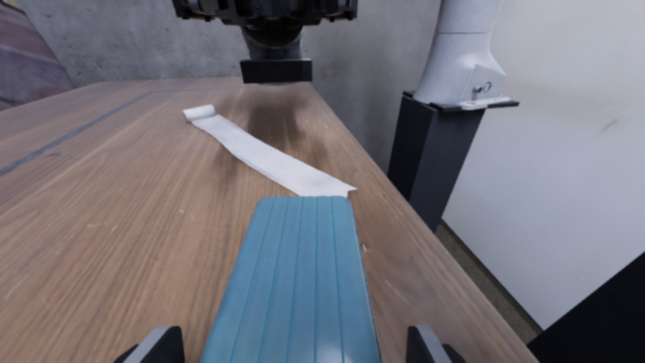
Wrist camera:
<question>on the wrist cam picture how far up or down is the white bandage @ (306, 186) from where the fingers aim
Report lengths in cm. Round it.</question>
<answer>3 up</answer>
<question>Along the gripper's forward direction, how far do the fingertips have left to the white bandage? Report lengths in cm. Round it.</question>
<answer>16</answer>
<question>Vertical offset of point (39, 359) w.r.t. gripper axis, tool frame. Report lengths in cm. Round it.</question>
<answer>4 down</answer>
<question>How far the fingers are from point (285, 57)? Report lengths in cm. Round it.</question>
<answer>32</answer>
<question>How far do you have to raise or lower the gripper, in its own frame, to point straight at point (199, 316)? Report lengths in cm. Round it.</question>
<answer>3 down</answer>
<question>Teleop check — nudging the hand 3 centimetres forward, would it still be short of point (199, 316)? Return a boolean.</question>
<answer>true</answer>
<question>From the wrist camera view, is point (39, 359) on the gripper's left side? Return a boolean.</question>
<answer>true</answer>
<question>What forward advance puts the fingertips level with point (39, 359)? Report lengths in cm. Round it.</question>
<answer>2</answer>
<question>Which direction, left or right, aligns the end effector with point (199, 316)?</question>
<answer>left</answer>
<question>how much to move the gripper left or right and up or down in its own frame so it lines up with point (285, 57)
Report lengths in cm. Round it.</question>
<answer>4 left / 19 up</answer>
